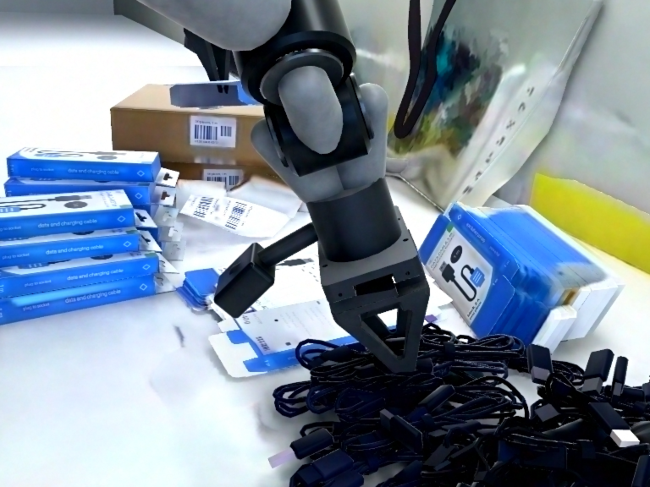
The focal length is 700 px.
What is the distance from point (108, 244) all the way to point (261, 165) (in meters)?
0.296

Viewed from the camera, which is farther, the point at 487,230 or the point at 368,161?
the point at 487,230

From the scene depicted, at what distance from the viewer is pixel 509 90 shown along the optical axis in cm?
100.4

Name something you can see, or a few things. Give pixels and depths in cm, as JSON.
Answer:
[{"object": "black coiled cable", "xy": [465, 352], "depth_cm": 51.8}, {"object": "cable hank", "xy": [420, 422], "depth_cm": 50.1}, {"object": "cable box", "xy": [63, 251], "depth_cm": 67.4}]

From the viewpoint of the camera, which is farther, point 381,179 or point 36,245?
point 36,245

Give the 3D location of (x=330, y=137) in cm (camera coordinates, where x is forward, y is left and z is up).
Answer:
(39.4, -0.3, 6.0)

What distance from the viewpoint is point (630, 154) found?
2.865 ft

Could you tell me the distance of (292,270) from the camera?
0.771m

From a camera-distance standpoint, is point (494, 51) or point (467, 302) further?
point (494, 51)

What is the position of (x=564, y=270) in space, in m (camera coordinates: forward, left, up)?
(0.655, -0.225, -0.025)

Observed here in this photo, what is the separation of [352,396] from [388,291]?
96 mm

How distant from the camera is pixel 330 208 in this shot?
45.0 centimetres

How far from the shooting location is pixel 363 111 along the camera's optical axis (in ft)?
1.323

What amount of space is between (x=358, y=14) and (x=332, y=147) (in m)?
1.152

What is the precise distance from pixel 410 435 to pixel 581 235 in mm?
600

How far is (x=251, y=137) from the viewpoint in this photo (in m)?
0.422

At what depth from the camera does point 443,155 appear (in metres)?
1.098

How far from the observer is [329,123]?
383 mm
